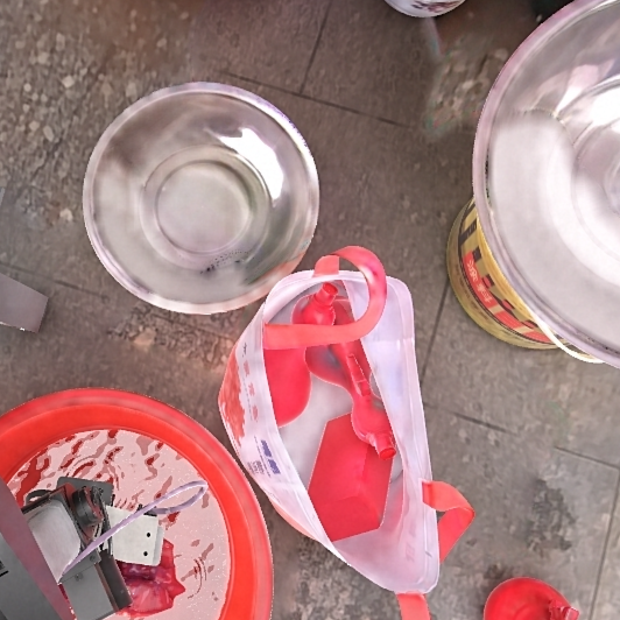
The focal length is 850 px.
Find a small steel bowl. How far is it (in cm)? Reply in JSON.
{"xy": [190, 178], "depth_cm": 133.2}
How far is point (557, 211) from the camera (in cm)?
96.4
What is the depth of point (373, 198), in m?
1.317
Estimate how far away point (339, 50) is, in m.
1.380
